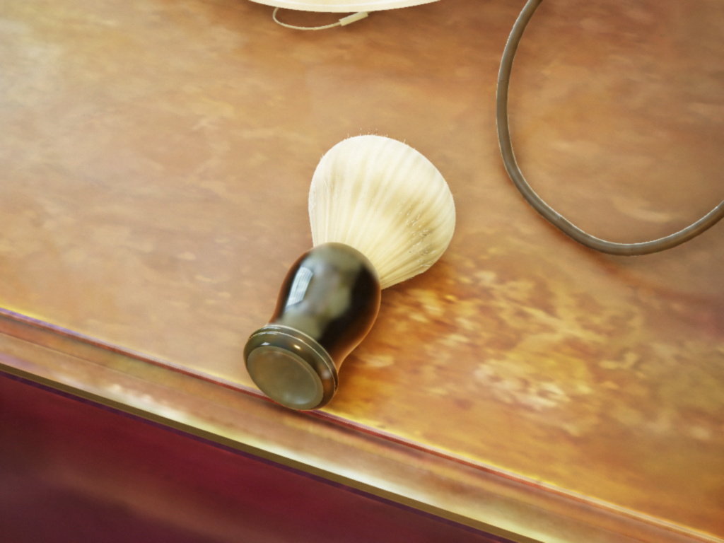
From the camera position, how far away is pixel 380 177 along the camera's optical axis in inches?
37.95

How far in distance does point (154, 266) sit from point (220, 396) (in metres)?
0.069

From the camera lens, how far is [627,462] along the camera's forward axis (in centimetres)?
92.4

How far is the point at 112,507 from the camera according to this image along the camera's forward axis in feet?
3.422

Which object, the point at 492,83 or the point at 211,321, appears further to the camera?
the point at 492,83

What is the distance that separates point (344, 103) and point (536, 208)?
97mm

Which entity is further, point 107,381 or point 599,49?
point 599,49

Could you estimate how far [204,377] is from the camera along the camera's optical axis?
963mm

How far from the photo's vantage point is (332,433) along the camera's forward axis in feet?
3.100

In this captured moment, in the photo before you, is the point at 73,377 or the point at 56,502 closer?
the point at 73,377

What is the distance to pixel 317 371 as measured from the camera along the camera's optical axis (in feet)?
3.035

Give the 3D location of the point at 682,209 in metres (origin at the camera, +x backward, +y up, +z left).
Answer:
(-1.013, 0.023, -0.118)

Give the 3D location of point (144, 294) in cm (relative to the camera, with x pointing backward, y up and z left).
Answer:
(-99.4, -0.8, 7.9)

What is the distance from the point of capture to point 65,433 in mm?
1025

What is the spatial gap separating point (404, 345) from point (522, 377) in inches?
1.74

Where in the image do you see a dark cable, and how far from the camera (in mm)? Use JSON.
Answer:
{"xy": [508, 157], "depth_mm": 1030}

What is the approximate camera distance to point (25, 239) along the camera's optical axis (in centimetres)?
101.8

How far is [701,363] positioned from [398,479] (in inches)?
4.47
